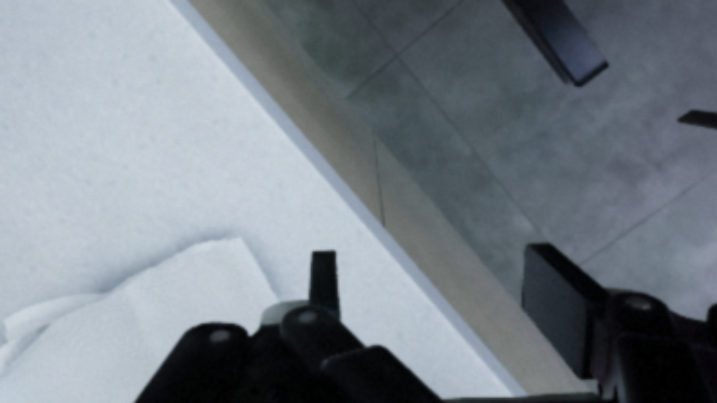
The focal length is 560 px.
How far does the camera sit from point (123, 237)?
320 millimetres

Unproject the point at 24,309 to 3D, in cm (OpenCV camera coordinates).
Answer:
(-20.6, 6.6, 33.1)

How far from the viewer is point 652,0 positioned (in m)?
1.095

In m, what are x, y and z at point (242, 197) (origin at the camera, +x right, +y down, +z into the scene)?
(-0.067, -0.002, 0.313)

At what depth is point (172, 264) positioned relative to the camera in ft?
1.019

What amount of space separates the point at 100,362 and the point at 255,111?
0.581 ft

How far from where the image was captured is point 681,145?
3.823ft

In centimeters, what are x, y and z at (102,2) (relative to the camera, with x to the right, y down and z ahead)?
(-13.8, -10.6, 28.6)

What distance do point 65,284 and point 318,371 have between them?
0.284 metres

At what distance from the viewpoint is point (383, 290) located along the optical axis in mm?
327

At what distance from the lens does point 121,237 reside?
320 mm

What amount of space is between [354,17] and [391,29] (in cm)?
7.6

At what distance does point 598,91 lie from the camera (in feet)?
3.734

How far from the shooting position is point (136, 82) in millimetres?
297

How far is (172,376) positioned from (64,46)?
25.9cm

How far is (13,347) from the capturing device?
32.2cm
